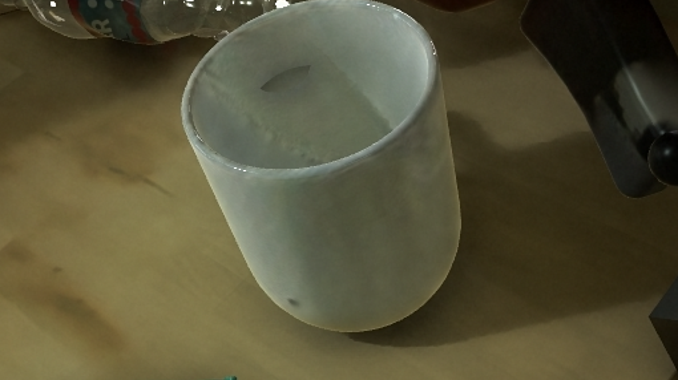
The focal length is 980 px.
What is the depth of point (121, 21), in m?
0.474
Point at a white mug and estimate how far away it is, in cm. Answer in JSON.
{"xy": [354, 102], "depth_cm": 35.7}
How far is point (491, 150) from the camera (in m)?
0.404
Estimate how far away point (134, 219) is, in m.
0.420
